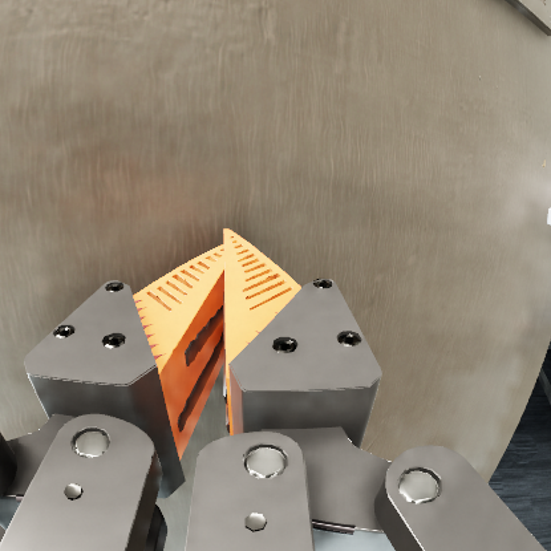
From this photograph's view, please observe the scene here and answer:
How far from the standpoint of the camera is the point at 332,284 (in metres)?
0.074

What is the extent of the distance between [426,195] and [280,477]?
0.149 m

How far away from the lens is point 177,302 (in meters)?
0.077

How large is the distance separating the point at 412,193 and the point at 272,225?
7.1 centimetres

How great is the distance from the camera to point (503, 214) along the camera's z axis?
0.680ft

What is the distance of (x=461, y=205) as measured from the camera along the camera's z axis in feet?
0.575

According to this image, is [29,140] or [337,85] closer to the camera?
[29,140]

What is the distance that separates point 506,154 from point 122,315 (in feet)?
0.750

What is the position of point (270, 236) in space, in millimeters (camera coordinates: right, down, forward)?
(-2, -13, 121)

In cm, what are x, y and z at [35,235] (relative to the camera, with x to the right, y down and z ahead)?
(-6.4, -0.8, 8.4)

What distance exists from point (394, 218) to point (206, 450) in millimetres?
131

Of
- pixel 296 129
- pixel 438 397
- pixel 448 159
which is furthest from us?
pixel 438 397

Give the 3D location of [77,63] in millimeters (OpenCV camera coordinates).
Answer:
(-51, -52, 74)

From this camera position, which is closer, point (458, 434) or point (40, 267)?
point (40, 267)

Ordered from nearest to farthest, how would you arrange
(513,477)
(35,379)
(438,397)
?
(35,379)
(438,397)
(513,477)

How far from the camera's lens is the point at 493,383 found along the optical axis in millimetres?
294

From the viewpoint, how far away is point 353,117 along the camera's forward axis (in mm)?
123

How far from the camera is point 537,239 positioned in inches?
10.12

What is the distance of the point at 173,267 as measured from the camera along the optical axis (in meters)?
0.107

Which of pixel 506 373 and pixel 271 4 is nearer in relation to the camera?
pixel 271 4

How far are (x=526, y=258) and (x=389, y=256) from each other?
17.9 centimetres

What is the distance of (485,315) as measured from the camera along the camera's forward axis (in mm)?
232

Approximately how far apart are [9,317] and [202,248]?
0.062m
